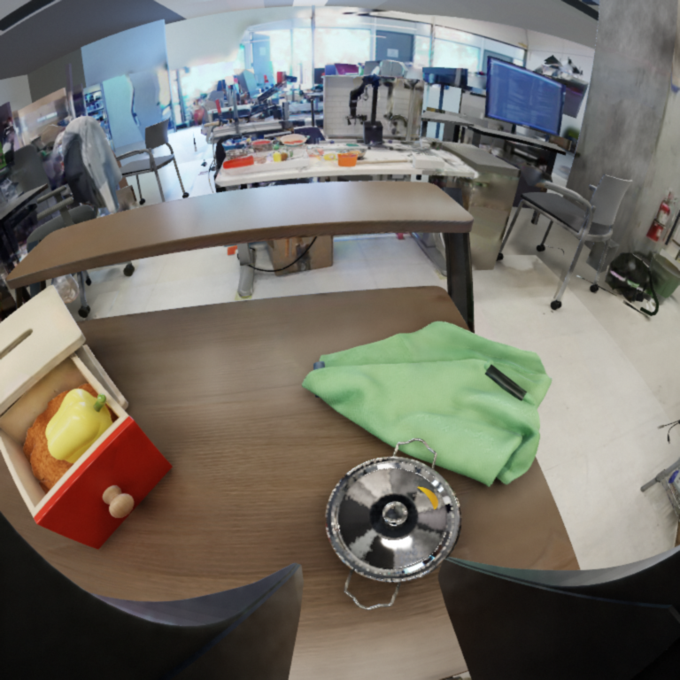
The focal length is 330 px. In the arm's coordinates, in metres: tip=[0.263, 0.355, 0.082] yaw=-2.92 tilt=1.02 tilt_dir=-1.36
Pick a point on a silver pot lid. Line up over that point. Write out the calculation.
Silver pot lid: pixel (385, 529)
Going straight down, the gripper lands at: (353, 590)
Gap right in the image: about 0.022 m
Gap up in the image: about 0.042 m
Image right, in the arm's axes = (cos(yaw), sin(yaw)) = (cos(-2.92), sin(-2.92)) = (-0.976, -0.220)
Image up, in the arm's axes = (-sin(yaw), cos(yaw)) = (0.220, -0.976)
Move = gap right * image right + gap up * image up = 0.022 * (-0.976, -0.220) + 0.042 * (0.220, -0.976) = (-0.012, -0.046) m
Target = tip + move = (0.263, 0.355) + (-0.012, -0.046) = (0.251, 0.309) m
Length of the move = sqrt((-0.012)^2 + (-0.046)^2) = 0.048 m
Lined up already (within 0.02 m)? 0.048 >= 0.02, so no
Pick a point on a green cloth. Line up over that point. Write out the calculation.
Green cloth: pixel (471, 382)
Going straight down, the gripper lands at: (353, 590)
Gap right in the image: about 0.128 m
Gap up in the image: about 0.191 m
Image right, in the arm's axes = (cos(yaw), sin(yaw)) = (cos(-2.92), sin(-2.92)) = (-0.976, -0.220)
Image up, in the arm's axes = (-sin(yaw), cos(yaw)) = (0.220, -0.976)
Move = gap right * image right + gap up * image up = 0.128 * (-0.976, -0.220) + 0.191 * (0.220, -0.976) = (-0.083, -0.215) m
Target = tip + move = (0.263, 0.355) + (-0.083, -0.215) = (0.180, 0.140) m
Length of the move = sqrt((-0.083)^2 + (-0.215)^2) = 0.230 m
Lined up already (within 0.02 m)? 0.230 >= 0.02, so no
